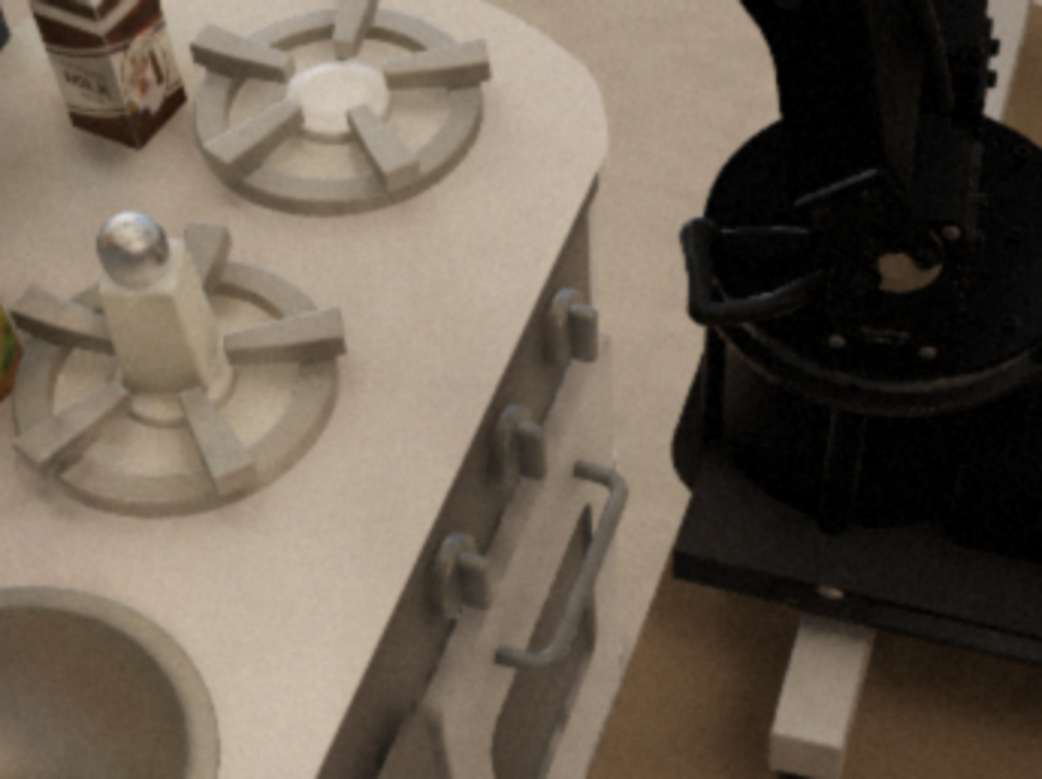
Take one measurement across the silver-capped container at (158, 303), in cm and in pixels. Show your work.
Real size ≈ 4.0 cm
Endpoints: (105, 319), (202, 291)
Apparent size = sqrt((202 - 105)^2 + (319 - 291)^2) = 101 px
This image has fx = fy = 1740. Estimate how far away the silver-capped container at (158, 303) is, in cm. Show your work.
Distance from the camera = focal length * real size / apparent size = 1740 * 4.0 / 101 = 68.9 cm
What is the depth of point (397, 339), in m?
0.72
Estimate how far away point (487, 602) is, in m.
0.73
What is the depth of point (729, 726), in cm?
52.1
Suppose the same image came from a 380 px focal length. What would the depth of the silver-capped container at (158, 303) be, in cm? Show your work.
Distance from the camera = focal length * real size / apparent size = 380 * 4.0 / 101 = 15.0 cm
